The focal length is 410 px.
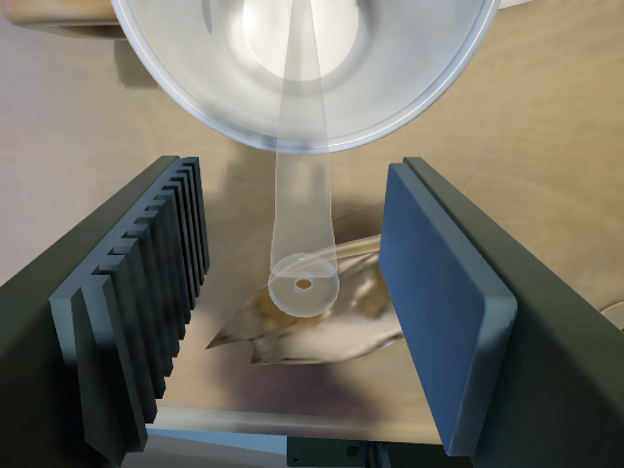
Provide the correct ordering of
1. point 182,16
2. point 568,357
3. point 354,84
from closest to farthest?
point 568,357, point 182,16, point 354,84

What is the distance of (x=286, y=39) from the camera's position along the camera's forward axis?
201 mm

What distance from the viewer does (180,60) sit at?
110 millimetres

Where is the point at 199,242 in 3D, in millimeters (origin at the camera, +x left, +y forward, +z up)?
(22, 79, -2)

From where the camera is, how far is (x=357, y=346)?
10.52 inches

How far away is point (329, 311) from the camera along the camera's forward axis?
242 millimetres

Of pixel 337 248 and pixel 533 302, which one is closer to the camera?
pixel 533 302

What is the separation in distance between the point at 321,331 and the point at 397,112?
0.581 feet

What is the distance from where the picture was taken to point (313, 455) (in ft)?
2.986

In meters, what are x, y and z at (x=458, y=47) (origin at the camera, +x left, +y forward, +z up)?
(-0.034, 0.097, 0.044)

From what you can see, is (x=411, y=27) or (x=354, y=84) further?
(x=354, y=84)

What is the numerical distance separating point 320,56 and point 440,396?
188 mm

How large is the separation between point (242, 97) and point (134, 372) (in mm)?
118

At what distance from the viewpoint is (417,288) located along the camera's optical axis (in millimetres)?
61

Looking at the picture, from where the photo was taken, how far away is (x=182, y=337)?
0.219ft

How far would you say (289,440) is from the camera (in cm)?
89.2

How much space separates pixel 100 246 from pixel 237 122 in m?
0.064
